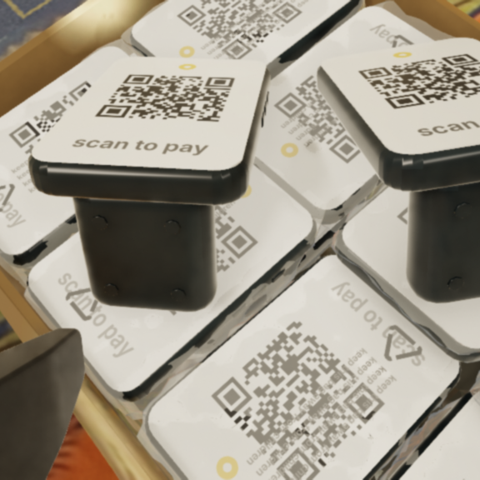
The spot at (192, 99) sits two hundred twenty-four millimetres from the gripper's fingertips.
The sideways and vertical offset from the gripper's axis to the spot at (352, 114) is thirty-two millimetres right and twenty-seven millimetres up.
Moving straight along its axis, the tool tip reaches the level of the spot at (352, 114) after one hundred ninety-five millimetres.
